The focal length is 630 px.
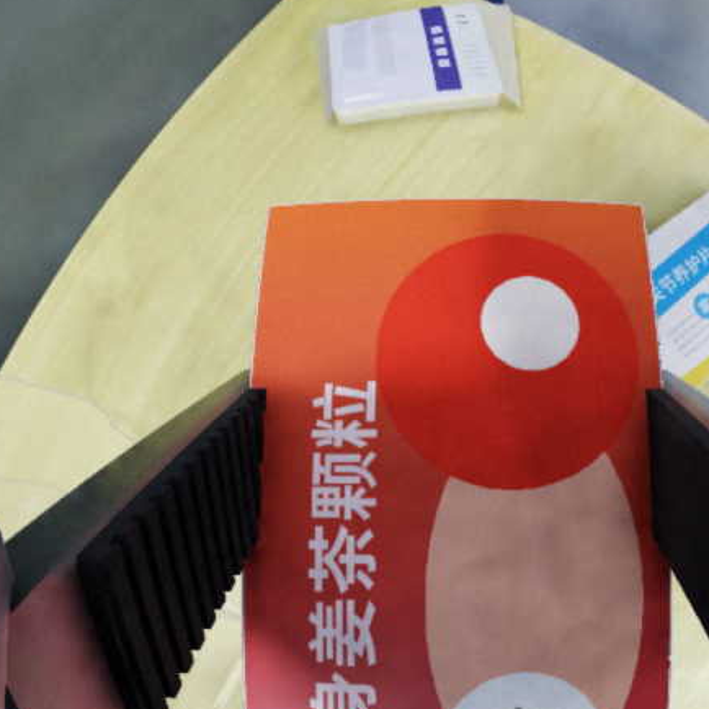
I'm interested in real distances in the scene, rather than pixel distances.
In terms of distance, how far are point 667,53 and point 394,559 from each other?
1.390 feet

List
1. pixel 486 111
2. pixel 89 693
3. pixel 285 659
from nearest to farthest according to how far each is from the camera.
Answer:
pixel 89 693
pixel 285 659
pixel 486 111

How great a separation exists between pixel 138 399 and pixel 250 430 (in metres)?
0.266

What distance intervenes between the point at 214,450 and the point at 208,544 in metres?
0.012

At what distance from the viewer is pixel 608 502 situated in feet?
0.280

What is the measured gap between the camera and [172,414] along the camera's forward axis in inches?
13.02

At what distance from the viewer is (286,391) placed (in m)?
0.099

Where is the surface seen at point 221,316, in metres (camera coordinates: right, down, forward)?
(-0.073, -0.022, 0.339)

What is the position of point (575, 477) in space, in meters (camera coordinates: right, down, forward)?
(0.033, 0.018, 0.087)

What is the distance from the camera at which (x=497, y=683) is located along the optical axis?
0.262 ft

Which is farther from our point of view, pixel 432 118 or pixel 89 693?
pixel 432 118

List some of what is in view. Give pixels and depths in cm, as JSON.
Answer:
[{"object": "white packet", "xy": [366, 54], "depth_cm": 34.0}]

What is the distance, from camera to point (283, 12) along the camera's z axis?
0.380 meters

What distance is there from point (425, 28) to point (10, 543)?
0.367 meters

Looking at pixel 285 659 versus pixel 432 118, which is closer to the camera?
pixel 285 659

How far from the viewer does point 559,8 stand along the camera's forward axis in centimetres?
37.9

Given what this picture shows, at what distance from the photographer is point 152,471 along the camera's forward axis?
6.6 cm

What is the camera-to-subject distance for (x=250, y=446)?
0.091 metres
